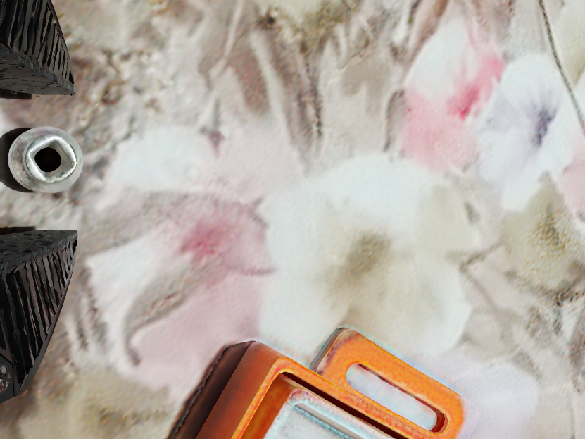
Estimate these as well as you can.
Prompt: Point (420, 376) — how much sideways and how much up or down to line up?
A: left by 9 centimeters; up by 7 centimeters B: left by 9 centimeters; down by 7 centimeters C: right by 9 centimeters; up by 7 centimeters D: right by 9 centimeters; down by 7 centimeters
Response: D

Prompt: How much space is there between your fingertips and point (333, 375)?
A: 11 centimeters B: 8 centimeters
Response: A

Prompt: Point (318, 385) sideways from the fingers: how far?
A: right by 6 centimeters B: left by 6 centimeters
Response: A

Prompt: Is point (318, 385) still farther away than 2 centimeters along the line the tool tip is pointing?
A: No B: Yes
Response: B

